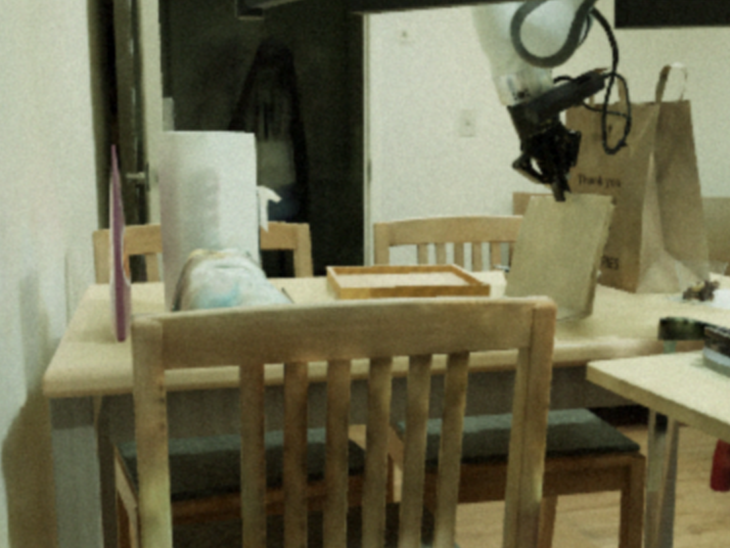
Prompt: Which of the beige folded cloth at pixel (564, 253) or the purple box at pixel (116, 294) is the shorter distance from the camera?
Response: purple box

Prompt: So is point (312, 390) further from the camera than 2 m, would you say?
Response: nope

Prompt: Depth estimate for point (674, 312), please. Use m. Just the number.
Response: 1.54

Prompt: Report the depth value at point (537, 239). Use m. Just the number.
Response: 1.58

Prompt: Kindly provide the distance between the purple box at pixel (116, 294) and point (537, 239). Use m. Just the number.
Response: 0.69

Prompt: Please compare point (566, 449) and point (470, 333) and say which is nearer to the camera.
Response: point (470, 333)

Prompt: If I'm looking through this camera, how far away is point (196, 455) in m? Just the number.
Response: 1.84

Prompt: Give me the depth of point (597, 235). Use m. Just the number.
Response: 1.45

